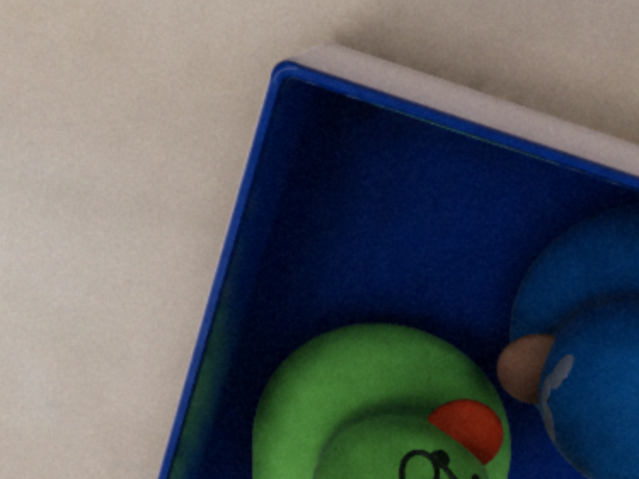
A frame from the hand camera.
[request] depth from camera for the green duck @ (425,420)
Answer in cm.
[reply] 10.9
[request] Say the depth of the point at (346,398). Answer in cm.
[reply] 12.0
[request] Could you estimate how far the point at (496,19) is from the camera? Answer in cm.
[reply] 12.2
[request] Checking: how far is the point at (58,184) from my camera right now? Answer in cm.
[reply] 13.9
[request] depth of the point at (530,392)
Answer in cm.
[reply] 11.0
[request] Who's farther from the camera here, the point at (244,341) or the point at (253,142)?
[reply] point at (244,341)
